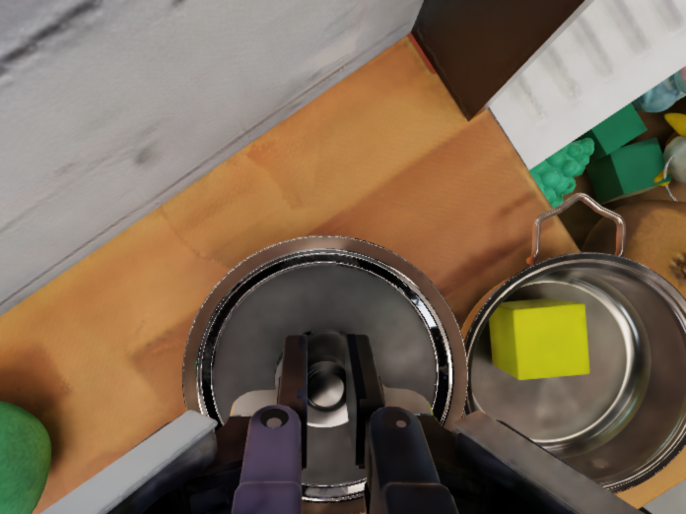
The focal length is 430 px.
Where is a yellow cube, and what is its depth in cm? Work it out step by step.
Position in the image: (527, 343)
Opposite edges: (535, 299), (542, 378)
Apparent size = √((542 - 535)² + (378 - 299)²) = 79 px
Actual size ≈ 3.5 cm
Distance from the camera = focal length · actual size / apparent size = 430 · 3.5 / 79 = 19.1 cm
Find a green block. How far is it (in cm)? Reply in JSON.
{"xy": [616, 169], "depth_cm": 27.3}
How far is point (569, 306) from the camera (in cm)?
17.3
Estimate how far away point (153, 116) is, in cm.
12.9
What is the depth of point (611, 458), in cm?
18.9
